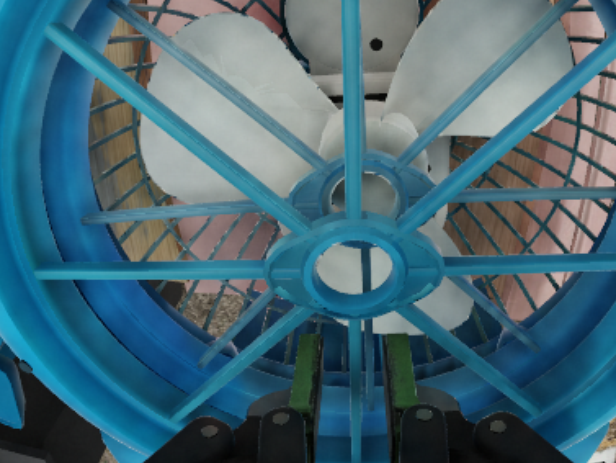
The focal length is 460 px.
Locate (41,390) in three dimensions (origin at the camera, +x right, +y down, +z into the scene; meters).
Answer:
(-0.360, 0.205, 0.523)

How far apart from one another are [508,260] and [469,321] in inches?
5.52

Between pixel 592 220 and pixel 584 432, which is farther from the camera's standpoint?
pixel 592 220

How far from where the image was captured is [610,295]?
0.155m

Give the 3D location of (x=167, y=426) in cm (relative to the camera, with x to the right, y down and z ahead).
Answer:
(-5.8, 7.8, 17.0)

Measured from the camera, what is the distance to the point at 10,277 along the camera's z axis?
127 mm

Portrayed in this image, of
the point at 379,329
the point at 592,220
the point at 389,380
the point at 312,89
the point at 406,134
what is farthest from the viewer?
the point at 592,220

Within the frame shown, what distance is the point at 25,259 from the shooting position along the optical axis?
13.1cm

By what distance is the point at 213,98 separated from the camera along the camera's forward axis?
0.590ft

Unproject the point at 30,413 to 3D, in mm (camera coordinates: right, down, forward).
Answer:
(-355, 222, 481)

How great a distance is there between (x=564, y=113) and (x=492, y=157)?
19.6cm

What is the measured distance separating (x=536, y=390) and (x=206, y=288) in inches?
8.93

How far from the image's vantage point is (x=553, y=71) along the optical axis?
0.530 ft

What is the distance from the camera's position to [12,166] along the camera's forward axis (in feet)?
0.374

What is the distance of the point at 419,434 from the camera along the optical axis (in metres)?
0.105

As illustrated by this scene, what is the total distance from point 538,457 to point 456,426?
0.026 metres

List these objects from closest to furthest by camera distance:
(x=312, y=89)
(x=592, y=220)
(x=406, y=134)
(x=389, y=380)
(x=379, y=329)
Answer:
(x=389, y=380)
(x=406, y=134)
(x=312, y=89)
(x=379, y=329)
(x=592, y=220)

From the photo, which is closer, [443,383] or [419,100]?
[419,100]

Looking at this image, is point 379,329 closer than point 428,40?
No

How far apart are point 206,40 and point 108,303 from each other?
110 mm

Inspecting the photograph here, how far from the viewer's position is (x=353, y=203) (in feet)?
0.372

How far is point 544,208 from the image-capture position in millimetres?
276

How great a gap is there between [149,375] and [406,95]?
0.150m
